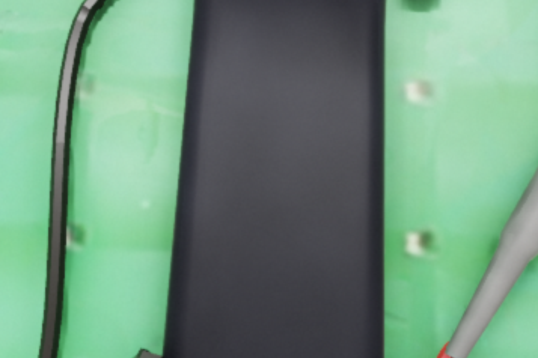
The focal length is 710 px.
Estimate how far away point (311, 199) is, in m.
0.153
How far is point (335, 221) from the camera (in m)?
0.152
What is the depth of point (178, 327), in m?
0.147
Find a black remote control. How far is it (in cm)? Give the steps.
Location: (272, 39)
Opposite edges: (179, 163), (385, 167)
Span in the image = sqrt((385 - 179)**2 + (167 - 163)**2) = 206 px
Real span ~ 4.5 cm
Depth = focal length * real span / span in the image = 710 * 4.5 / 206 = 15.5 cm
